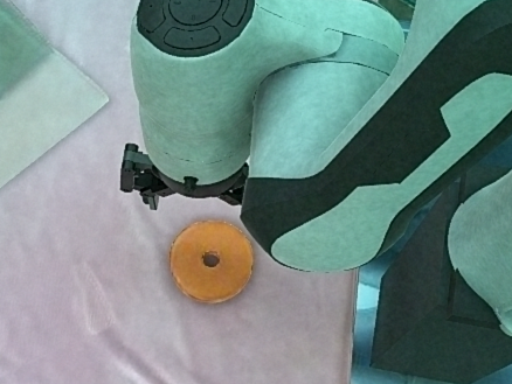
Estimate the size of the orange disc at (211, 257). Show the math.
Real size ≈ 9.0 cm
Endpoints: (211, 220), (211, 303)
Size in pixels = 303 − 220 = 83 px
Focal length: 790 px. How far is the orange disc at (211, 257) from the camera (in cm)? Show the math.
Depth = focal length × real size ÷ size in pixels = 790 × 9.0 ÷ 83 = 85.7 cm
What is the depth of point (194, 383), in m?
0.795
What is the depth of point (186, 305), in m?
0.829
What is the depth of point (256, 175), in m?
0.485
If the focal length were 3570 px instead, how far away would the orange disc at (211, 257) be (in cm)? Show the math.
Depth = focal length × real size ÷ size in pixels = 3570 × 9.0 ÷ 83 = 387.1 cm
